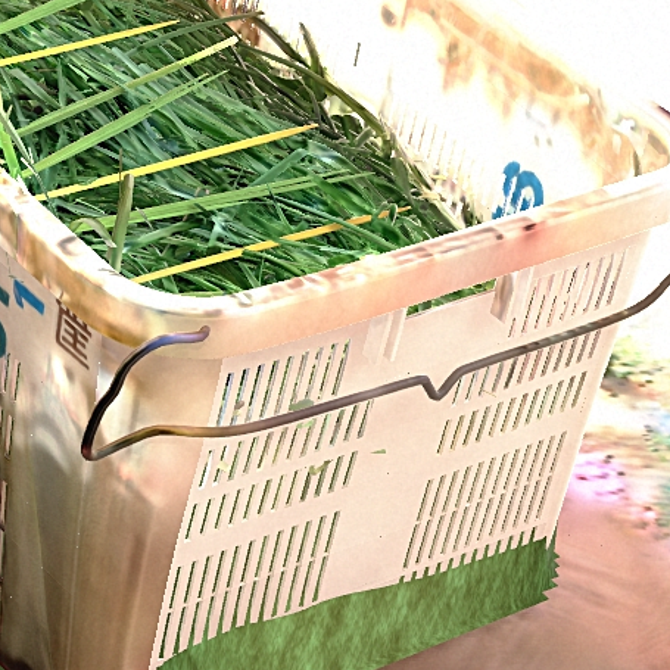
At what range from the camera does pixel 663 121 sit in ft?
6.248

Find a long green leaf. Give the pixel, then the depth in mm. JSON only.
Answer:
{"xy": [226, 198], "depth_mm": 1937}

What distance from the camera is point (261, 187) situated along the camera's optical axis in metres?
1.953

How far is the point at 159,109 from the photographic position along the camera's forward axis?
202.2 centimetres

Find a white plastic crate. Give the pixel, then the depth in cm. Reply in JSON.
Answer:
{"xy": [480, 61], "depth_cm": 203.3}

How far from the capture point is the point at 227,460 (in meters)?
1.735

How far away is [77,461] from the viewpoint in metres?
1.735

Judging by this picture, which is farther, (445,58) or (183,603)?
(445,58)

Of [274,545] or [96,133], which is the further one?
[96,133]

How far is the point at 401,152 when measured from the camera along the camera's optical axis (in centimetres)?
210.2

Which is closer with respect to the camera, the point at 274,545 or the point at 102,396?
the point at 102,396

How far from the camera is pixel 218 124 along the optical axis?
203.1 centimetres

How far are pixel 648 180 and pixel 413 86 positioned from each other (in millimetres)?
304

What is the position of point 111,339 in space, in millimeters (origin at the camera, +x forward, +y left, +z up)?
(1670, 128, -3)

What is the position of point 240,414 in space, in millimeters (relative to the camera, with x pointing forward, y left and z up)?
(1708, 55, -47)

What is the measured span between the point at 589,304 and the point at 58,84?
1.373 feet

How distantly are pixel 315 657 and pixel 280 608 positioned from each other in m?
0.064

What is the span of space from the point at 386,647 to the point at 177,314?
427 mm

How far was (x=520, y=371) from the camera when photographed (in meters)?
1.921
